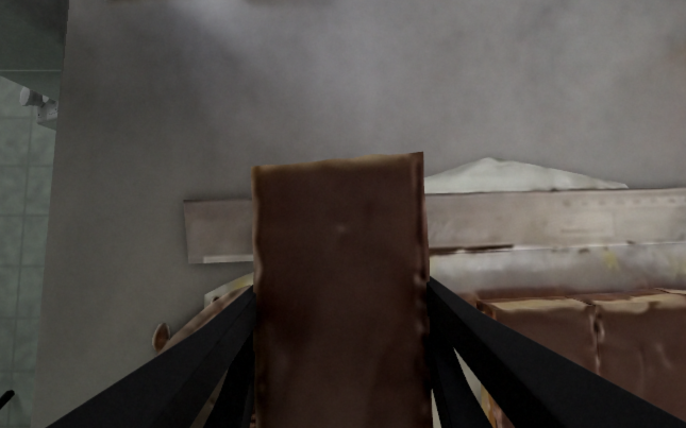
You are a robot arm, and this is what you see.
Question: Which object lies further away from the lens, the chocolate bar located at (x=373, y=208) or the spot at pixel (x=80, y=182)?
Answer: The spot at pixel (x=80, y=182)

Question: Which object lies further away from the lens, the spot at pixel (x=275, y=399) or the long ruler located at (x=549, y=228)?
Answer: The long ruler located at (x=549, y=228)

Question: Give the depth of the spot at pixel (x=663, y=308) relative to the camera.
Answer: 16.1 cm

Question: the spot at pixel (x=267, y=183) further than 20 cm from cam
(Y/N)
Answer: N

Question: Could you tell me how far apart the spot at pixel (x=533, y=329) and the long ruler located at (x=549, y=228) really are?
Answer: 6.2 cm

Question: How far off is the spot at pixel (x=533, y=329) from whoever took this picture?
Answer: 16.0 cm

